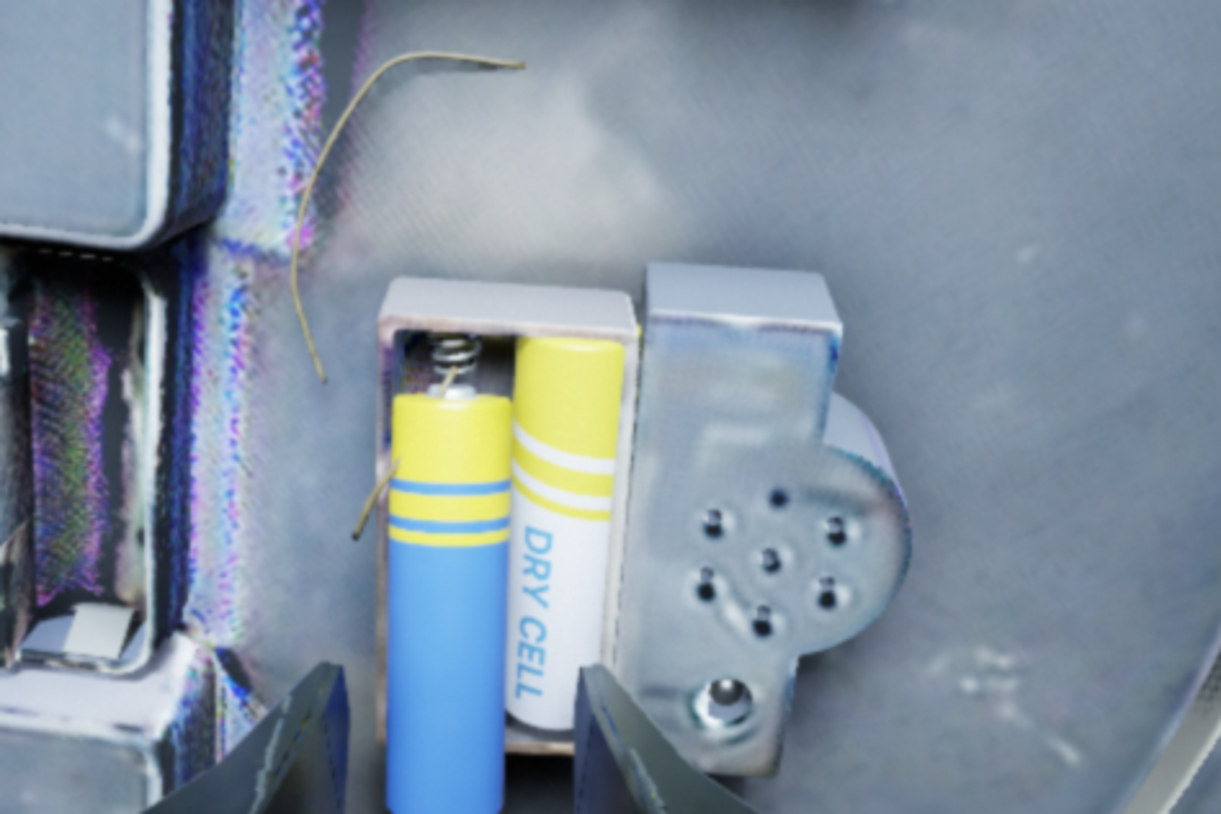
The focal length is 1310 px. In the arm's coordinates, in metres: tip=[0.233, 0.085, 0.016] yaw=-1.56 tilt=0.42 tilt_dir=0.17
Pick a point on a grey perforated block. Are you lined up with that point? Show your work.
Grey perforated block: at (797, 472)
Where the gripper would land: (468, 599)
Error right in the picture: about 0.036 m
Error up in the picture: about 0.021 m
Picture right, in the arm's axes = (cos(yaw), sin(yaw)) = (cos(-1.56), sin(-1.56)) = (0.011, -1.000)
Picture up, in the arm's axes = (-sin(yaw), cos(yaw)) = (1.000, 0.011)
Move = error right * picture right + error up * picture up = 0.036 * (0.011, -1.000) + 0.021 * (1.000, 0.011) = (0.021, -0.036) m
New position = tip + move = (0.233, 0.085) + (0.021, -0.036) = (0.254, 0.049) m
Length of the move = sqrt(0.021^2 + (-0.036)^2) = 0.042 m
Lined up (within 0.02 m)? 0.042 >= 0.02, so no
